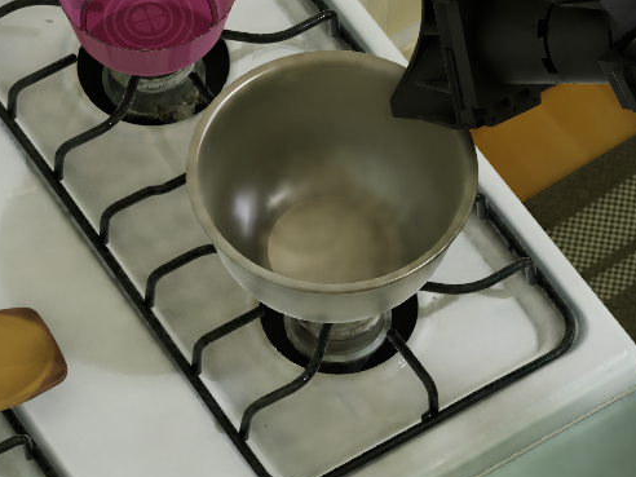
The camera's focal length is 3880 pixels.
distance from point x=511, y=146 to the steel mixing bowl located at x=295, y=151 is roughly 1.20 meters
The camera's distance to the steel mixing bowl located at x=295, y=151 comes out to 2.44 meters.
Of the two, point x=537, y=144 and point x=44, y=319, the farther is point x=537, y=144.
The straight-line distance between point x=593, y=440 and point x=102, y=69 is 0.45 meters.
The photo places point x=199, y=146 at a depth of 2.36 meters.
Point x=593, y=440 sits 2.45 meters from the camera.
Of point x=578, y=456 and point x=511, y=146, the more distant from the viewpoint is point x=511, y=146.
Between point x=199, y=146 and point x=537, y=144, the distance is 1.30 meters.
